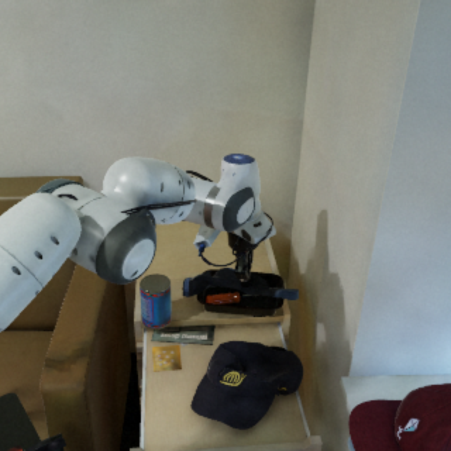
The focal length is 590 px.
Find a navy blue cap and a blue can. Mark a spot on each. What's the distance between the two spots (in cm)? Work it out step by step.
Navy blue cap: at (248, 367), depth ≈ 137.6 cm
Blue can: at (154, 309), depth ≈ 140.9 cm
Difference across the image ≈ 26.0 cm
Depth difference = 140.9 − 137.6 = 3.3 cm
Total distance = √(difference across the image² + depth difference²) = √(26.0² + 3.3²) = 26.2 cm
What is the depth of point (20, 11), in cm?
158.4
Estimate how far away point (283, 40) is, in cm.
166.2
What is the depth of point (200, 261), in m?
1.694
